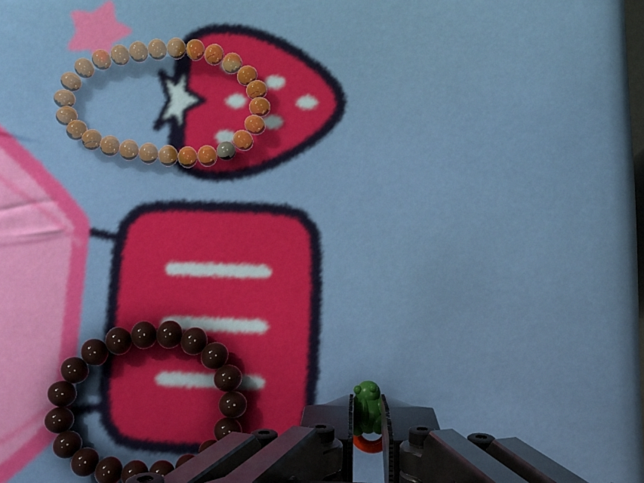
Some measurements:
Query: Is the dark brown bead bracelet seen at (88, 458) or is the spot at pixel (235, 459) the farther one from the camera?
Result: the dark brown bead bracelet seen at (88, 458)
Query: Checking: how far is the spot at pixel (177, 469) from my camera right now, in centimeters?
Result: about 13.6 centimeters
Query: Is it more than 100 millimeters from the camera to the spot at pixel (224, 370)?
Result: yes
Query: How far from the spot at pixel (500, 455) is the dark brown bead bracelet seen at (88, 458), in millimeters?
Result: about 162 millimeters
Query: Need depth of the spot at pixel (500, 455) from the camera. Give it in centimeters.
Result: about 14.9 centimeters
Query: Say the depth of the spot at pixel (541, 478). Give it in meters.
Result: about 0.135 meters
